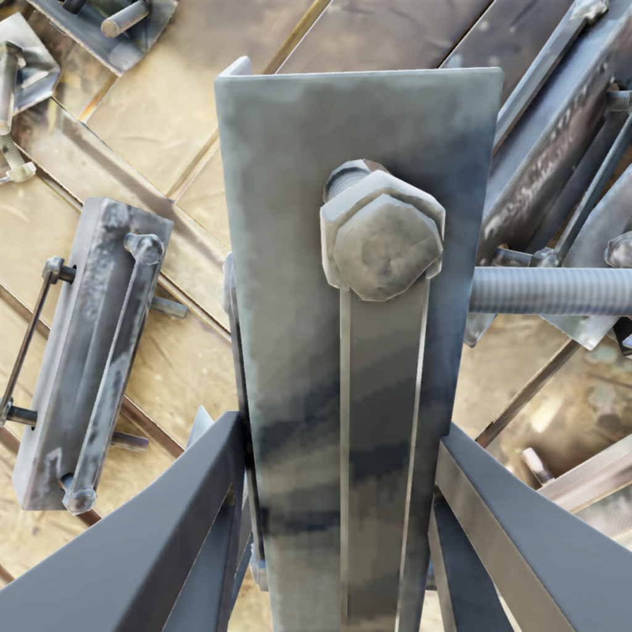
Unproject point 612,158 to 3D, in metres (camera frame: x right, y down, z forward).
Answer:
(0.109, -0.058, 0.207)

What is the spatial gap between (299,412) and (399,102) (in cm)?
5.0

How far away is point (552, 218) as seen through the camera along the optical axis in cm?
23.2

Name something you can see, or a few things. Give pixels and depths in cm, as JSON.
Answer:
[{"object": "grey bracket", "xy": [321, 419], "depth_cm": 9.4}]

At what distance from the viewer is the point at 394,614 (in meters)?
0.10

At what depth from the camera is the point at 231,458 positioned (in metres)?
0.10

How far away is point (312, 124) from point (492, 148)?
0.02 metres

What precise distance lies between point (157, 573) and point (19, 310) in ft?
0.95

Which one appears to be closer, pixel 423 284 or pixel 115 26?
pixel 423 284

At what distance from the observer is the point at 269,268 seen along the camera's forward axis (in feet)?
0.26

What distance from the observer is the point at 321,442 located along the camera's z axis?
96 mm

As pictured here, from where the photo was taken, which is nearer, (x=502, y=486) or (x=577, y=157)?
(x=502, y=486)

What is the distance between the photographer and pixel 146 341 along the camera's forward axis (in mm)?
295

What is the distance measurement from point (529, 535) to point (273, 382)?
0.04m

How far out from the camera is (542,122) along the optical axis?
21.8cm

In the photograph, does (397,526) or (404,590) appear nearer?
(397,526)

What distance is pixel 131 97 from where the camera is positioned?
0.29 metres

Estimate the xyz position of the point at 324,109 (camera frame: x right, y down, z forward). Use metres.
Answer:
(0.001, -0.025, 0.069)
